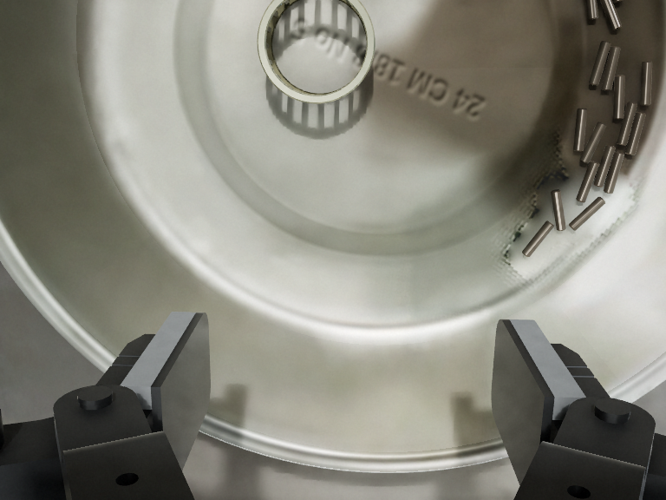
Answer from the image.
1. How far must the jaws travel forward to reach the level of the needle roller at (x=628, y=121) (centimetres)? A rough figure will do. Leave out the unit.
9
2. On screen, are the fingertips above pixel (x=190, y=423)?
Yes
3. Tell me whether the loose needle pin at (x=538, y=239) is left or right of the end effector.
right
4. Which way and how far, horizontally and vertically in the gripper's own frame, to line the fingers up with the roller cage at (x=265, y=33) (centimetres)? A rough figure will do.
left: 2, up: 7
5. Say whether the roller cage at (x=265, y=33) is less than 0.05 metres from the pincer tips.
No
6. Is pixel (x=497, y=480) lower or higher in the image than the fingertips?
Lower
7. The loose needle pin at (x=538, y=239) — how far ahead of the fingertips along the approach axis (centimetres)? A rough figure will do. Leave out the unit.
9
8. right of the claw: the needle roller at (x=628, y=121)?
Yes
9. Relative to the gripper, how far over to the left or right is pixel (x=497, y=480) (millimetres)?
right: 53
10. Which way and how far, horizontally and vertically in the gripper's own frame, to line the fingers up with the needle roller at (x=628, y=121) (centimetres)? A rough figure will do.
right: 8, up: 4
